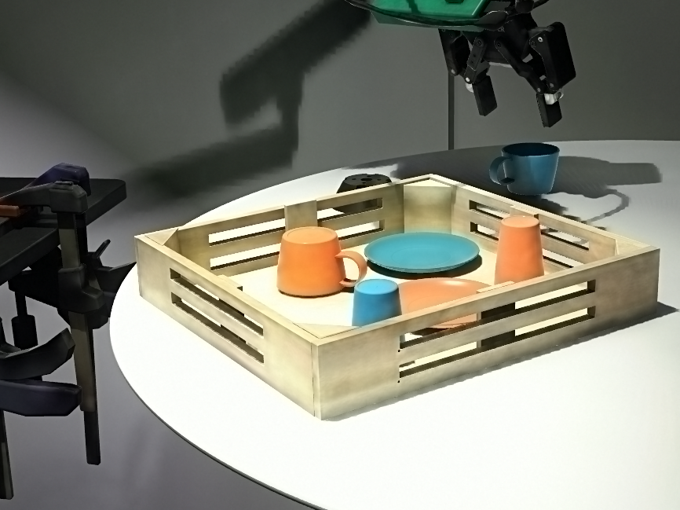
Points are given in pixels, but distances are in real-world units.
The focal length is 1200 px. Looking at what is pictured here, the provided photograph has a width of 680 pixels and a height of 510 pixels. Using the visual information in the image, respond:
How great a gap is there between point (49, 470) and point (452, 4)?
1587 mm

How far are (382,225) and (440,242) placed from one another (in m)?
0.061

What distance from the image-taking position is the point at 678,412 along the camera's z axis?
75.1cm

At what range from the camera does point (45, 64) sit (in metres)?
2.050

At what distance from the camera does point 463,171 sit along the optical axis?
131.6cm

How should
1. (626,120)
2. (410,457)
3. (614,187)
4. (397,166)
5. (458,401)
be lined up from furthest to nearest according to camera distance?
(626,120)
(397,166)
(614,187)
(458,401)
(410,457)

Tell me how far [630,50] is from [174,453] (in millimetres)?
1100

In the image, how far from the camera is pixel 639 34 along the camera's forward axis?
1.687 meters

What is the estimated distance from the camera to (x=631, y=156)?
135.0cm

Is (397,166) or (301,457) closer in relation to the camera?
(301,457)

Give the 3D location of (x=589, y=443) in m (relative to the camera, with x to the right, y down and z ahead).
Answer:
(0.149, 0.112, 0.716)

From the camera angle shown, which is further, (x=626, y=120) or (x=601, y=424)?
(x=626, y=120)

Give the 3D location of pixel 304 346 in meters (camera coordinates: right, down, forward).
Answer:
(-0.022, 0.057, 0.754)

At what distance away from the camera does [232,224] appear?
1.003 metres

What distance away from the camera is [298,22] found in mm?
1861

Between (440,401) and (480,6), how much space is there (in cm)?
40.1

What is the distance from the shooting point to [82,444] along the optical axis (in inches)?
90.14
